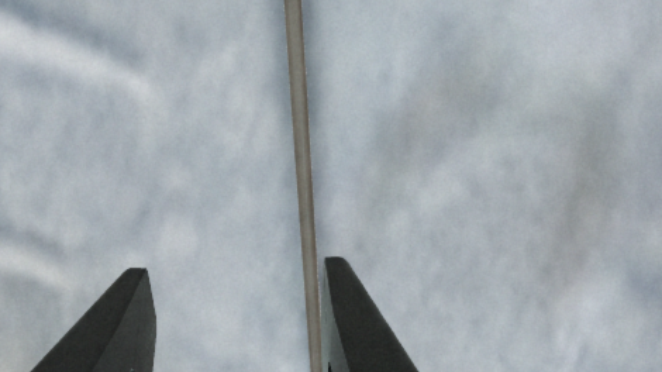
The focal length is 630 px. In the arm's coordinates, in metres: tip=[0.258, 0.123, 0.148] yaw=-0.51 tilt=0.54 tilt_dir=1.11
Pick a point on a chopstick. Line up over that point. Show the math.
Chopstick: pixel (290, 2)
Going straight down, the gripper lands at: (269, 191)
Offset right in the image ≈ 0.007 m
Offset up in the image ≈ 0.059 m
Image right, in the arm's axes = (cos(yaw), sin(yaw)) = (cos(-0.51), sin(-0.51)) = (0.873, -0.488)
Image up, in the arm's axes = (-sin(yaw), cos(yaw)) = (0.488, 0.873)
Move = offset right * image right + offset up * image up = 0.007 * (0.873, -0.488) + 0.059 * (0.488, 0.873) = (0.035, 0.048) m
Goal = tip + move = (0.258, 0.123) + (0.035, 0.048) = (0.293, 0.171) m
Distance to move = sqrt(0.035^2 + 0.048^2) = 0.059 m
Lined up before the move (within 0.02 m)? 0.059 >= 0.02, so no
